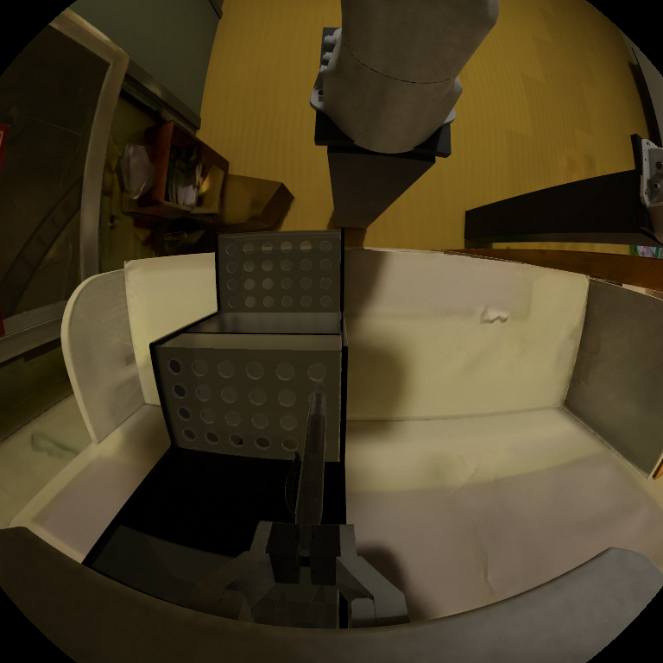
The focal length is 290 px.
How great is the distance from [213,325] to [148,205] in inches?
31.06

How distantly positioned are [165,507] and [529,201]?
1.064 meters

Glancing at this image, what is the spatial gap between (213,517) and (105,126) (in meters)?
0.774

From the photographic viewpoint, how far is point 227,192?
0.947 meters

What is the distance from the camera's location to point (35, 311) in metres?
0.324

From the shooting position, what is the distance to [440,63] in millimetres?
131

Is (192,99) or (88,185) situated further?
(192,99)

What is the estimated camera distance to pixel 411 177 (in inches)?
15.49

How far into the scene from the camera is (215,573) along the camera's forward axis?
2.19 inches

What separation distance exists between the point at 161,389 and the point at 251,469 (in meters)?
0.088

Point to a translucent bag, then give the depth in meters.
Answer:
(132,157), 0.617 meters

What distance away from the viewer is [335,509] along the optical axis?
0.492ft

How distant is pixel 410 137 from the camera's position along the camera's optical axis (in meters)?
0.268

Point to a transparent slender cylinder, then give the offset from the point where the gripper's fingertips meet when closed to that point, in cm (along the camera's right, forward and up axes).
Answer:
[311, 460], offset (0.0, 3.2, 1.7)

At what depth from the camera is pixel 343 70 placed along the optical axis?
190mm

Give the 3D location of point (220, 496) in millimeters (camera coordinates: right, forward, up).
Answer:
(-71, 154, -106)

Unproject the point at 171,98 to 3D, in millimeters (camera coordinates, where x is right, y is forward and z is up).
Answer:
(-683, 808, 993)

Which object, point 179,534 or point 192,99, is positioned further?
point 192,99

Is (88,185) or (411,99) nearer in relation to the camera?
(411,99)

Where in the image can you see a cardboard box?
[243,209]
